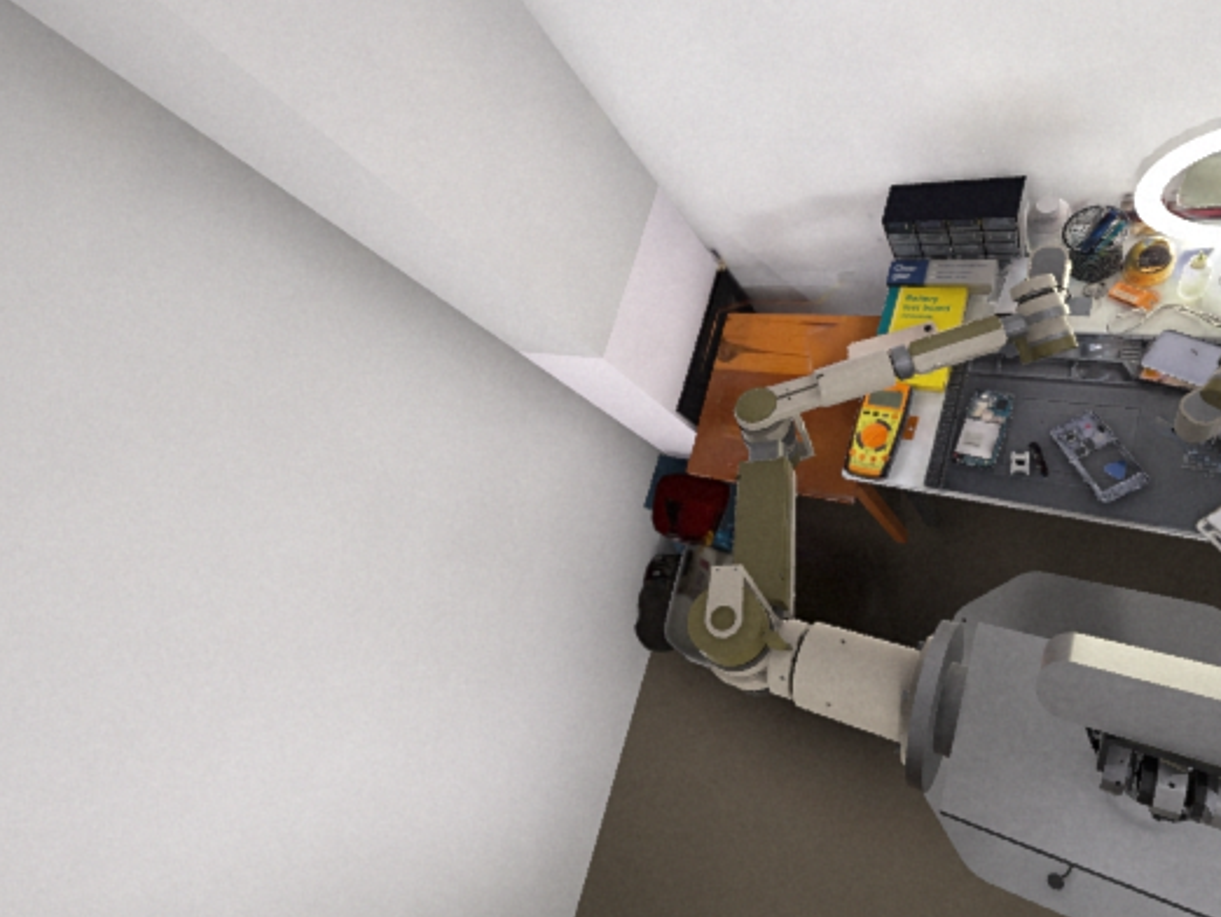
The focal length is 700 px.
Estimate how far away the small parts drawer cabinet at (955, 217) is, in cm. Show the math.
Real span ≈ 14.3 cm
Endpoints: (955, 180), (955, 259)
Span in pixels = 259 - 180 = 79 px
Distance from the camera = focal length * real span / span in pixels = 700 * 14.3 / 79 = 126.7 cm
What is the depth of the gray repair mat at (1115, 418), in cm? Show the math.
Real span ≈ 30.9 cm
Endpoints: (1099, 516), (1130, 334)
Span in pixels = sqrt((1130 - 1099)^2 + (516 - 334)^2) = 185 px
Distance from the camera = focal length * real span / span in pixels = 700 * 30.9 / 185 = 116.9 cm
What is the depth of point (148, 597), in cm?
103.3
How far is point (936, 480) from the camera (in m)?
1.24
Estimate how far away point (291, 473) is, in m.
1.19
